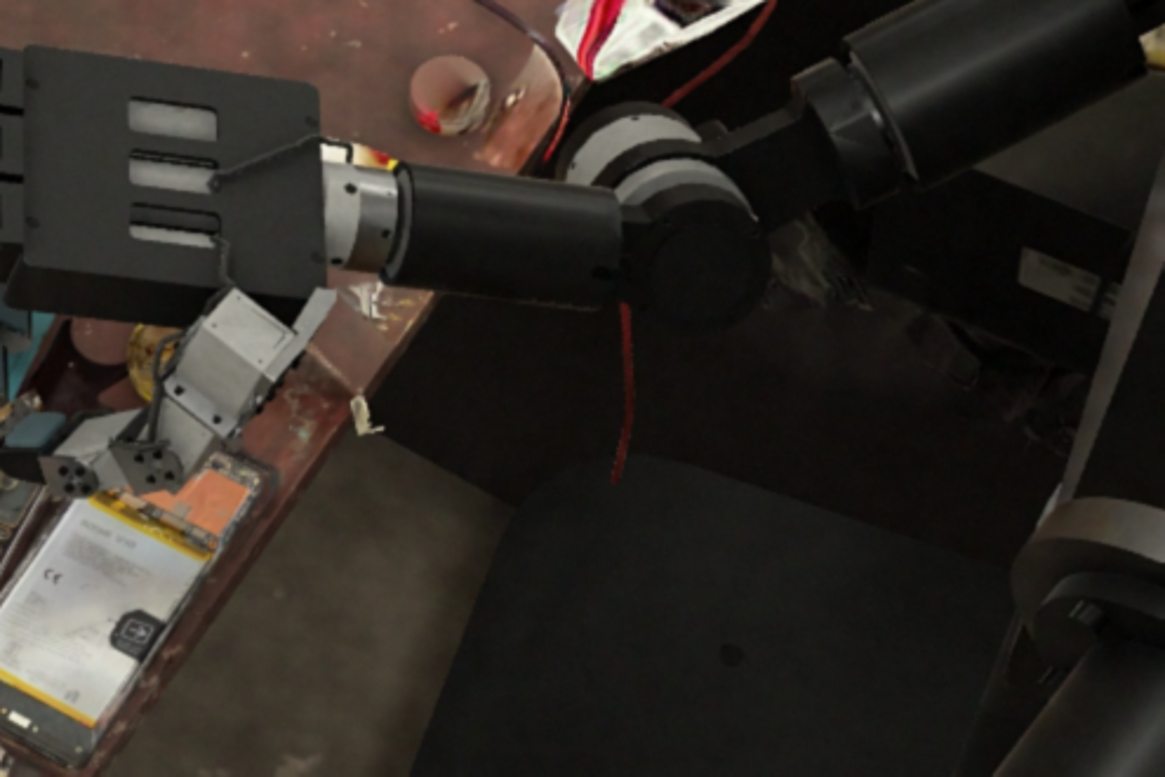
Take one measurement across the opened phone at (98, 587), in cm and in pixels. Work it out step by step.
Real size ≈ 7.5 cm
Edges: (32, 544), (171, 636)
Apparent size = √((171 − 32)² + (636 − 544)²) = 167 px
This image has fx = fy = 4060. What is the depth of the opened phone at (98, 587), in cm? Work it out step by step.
Distance = focal length × real size ÷ apparent size = 4060 × 7.5 ÷ 167 = 182.3 cm
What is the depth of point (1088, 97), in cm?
167.4
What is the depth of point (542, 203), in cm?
161.3
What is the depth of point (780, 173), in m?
1.68
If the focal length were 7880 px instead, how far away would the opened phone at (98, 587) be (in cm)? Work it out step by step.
Distance = focal length × real size ÷ apparent size = 7880 × 7.5 ÷ 167 = 353.9 cm
